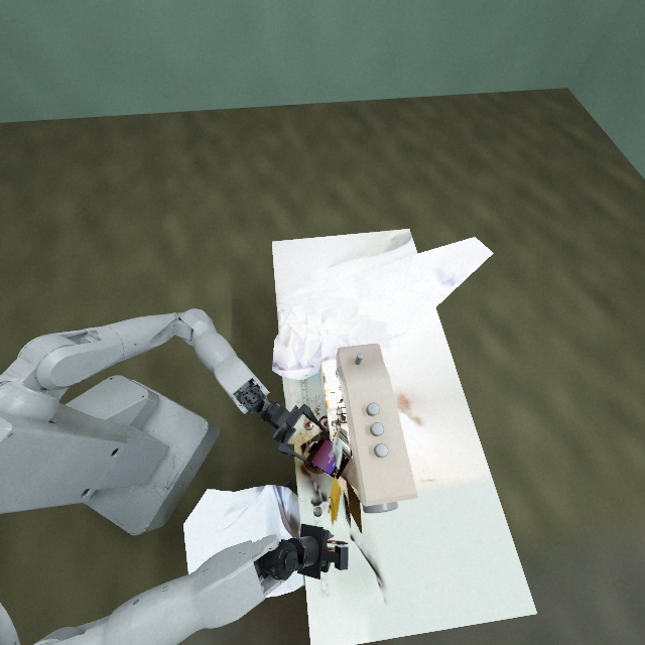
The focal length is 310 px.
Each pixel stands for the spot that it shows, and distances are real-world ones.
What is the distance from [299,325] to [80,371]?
623 millimetres

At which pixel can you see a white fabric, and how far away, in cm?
(300, 346), 104.2 cm

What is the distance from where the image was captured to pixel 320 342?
3.418 ft

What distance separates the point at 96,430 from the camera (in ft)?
2.99

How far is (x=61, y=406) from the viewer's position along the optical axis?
97.6 cm

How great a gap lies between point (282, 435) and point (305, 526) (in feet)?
0.74

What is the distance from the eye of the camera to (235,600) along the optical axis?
1.965 feet

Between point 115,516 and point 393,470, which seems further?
point 115,516

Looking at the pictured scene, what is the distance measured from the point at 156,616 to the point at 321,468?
16.08 inches

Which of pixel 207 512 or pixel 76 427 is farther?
pixel 207 512

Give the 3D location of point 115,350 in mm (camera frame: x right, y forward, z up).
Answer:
(-582, 863, -78)

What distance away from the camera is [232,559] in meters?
0.64

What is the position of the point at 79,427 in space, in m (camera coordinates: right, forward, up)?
(-0.668, 0.844, -0.289)

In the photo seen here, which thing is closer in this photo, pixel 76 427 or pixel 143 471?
pixel 76 427

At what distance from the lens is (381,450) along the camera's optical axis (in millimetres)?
596

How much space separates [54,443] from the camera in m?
0.71

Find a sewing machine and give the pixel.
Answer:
(377,436)

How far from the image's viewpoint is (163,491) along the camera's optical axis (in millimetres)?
1300

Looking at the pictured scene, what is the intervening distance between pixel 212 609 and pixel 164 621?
8.2 centimetres
